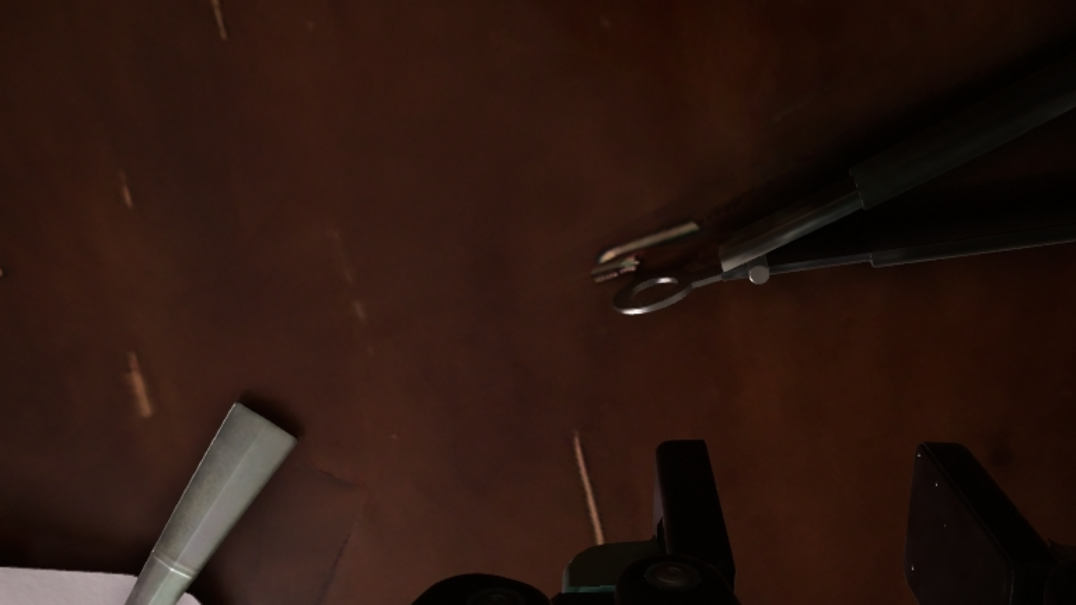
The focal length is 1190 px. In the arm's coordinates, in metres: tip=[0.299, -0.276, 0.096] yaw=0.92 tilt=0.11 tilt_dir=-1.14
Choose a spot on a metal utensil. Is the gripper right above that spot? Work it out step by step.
Metal utensil: at (174, 560)
Where the gripper would land: (733, 200)
Gap right in the picture ≈ -0.158 m
Gap up in the picture ≈ -0.111 m
Picture right, in the arm's axes = (cos(yaw), sin(yaw)) = (cos(0.92), sin(0.92)) = (0.606, 0.796)
Picture up, in the arm's axes = (-sin(yaw), cos(yaw)) = (-0.796, 0.606)
Move = gap right × picture right + gap up × picture up = -0.158 × (0.606, 0.796) + (-0.111) × (-0.796, 0.606) = (-0.007, -0.193) m
Goal = tip + move = (0.299, -0.276) + (-0.007, -0.193) = (0.292, -0.469) m
Distance to move = √((-0.007)² + (-0.193)²) = 0.193 m
Lined up (within 0.02 m)? 0.193 ≥ 0.02, so no
